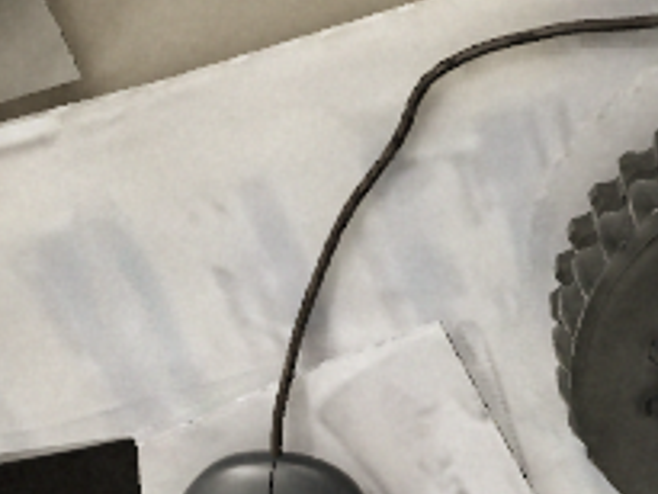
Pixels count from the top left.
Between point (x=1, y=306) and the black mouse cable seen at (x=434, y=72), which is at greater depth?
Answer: point (x=1, y=306)
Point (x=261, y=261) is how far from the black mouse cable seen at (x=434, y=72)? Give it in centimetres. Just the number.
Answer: 6.2
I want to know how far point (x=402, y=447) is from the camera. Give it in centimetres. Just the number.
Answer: 24.7
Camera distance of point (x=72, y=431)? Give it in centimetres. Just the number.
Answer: 26.2
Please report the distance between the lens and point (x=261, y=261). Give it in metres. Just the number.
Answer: 0.233
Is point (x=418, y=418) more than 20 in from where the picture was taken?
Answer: No.
